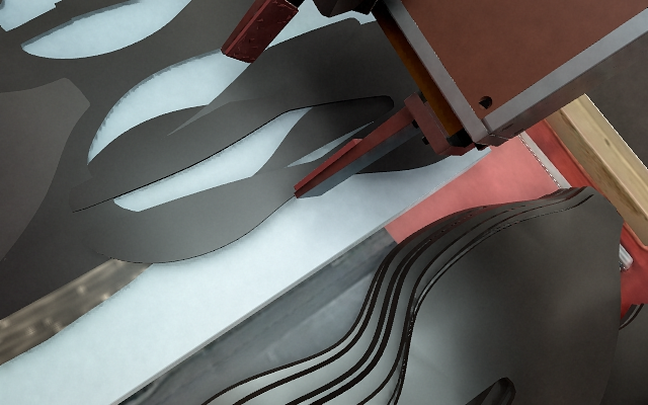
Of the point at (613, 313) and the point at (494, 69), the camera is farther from the point at (613, 313).
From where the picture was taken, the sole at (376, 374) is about 22.9 centimeters away.
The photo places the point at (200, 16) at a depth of 26.9 centimeters.
